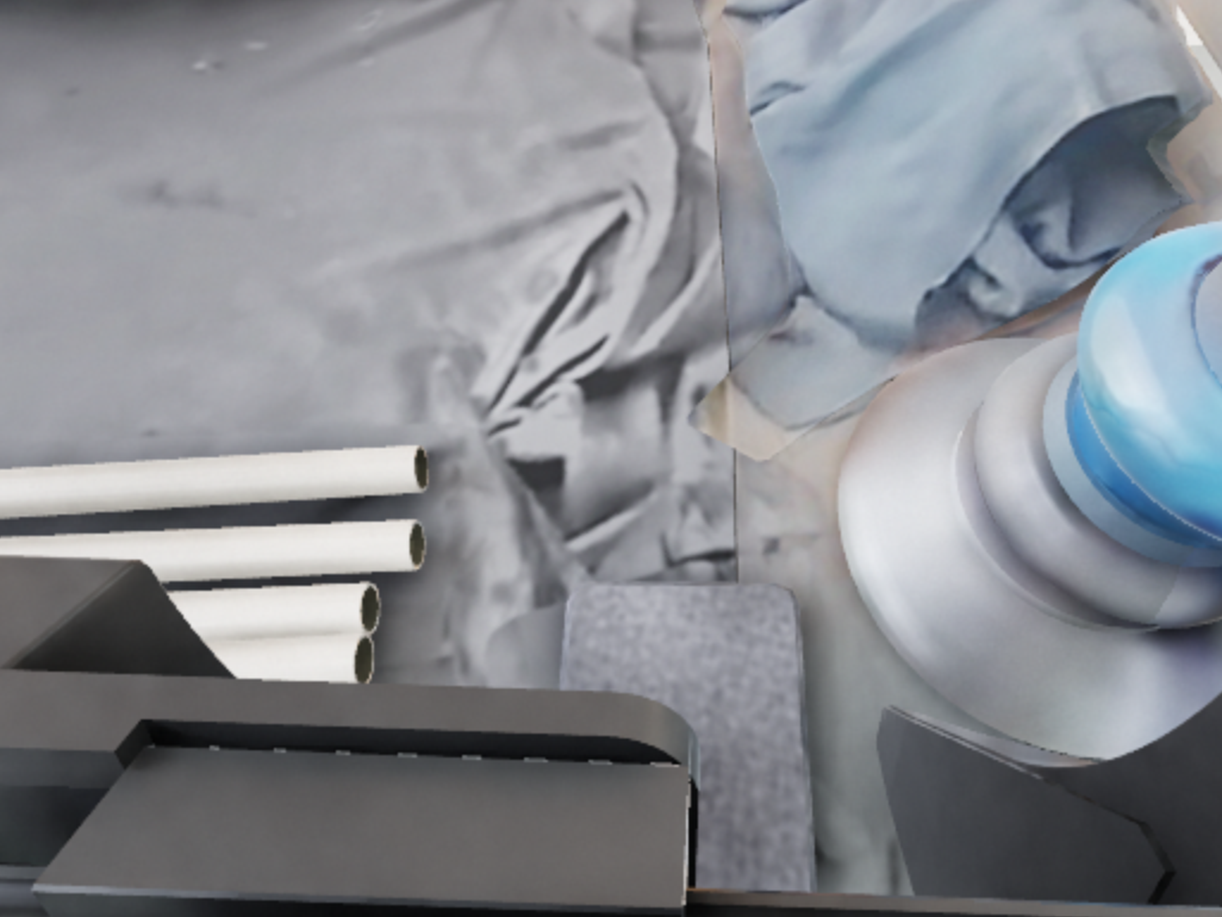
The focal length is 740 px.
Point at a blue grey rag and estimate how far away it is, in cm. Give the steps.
Position in the image: (889, 151)
Endpoints: (769, 173), (1176, 209)
Apparent size = √((1176 - 769)² + (209 - 173)²) = 409 px
Real size ≈ 12.8 cm
Depth = focal length · real size / apparent size = 740 · 12.8 / 409 = 23.2 cm
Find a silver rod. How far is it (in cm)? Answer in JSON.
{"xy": [301, 613], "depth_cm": 17.6}
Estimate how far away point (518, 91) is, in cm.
28.8
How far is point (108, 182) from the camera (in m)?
0.258
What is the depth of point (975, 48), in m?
0.240
